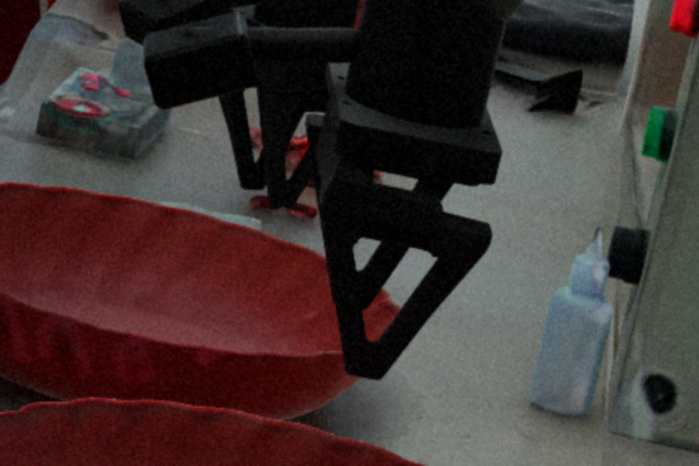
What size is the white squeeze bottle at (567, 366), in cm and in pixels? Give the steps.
True size: about 6.3 cm
Edge pixels: (557, 412), (585, 291)
Size in pixels = sqrt((585 - 557)^2 + (412 - 291)^2) = 124 px
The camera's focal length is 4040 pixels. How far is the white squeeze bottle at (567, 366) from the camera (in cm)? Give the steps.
Depth = focal length * true size / size in pixels = 4040 * 6.3 / 124 = 205.3 cm
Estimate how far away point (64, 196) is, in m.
2.043
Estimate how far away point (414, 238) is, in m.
1.574
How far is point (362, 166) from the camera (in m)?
1.578
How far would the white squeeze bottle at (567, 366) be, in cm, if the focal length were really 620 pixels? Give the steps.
Depth = focal length * true size / size in pixels = 620 * 6.3 / 124 = 31.5 cm
